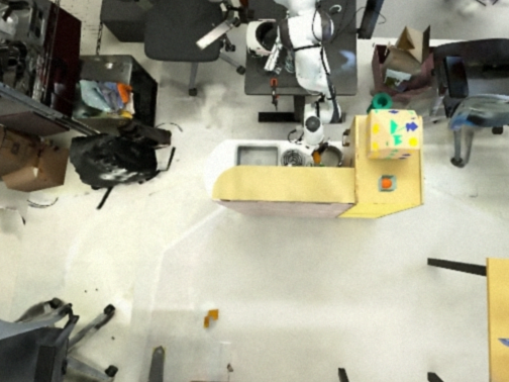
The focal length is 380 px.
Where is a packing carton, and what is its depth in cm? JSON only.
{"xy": [410, 50], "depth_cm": 217.8}
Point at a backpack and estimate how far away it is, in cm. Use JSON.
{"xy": [123, 164], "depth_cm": 242.3}
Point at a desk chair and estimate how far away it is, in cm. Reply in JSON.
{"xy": [16, 369], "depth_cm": 205.6}
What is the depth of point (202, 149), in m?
2.73
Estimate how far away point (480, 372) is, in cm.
238.7
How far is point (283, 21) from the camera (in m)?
1.46
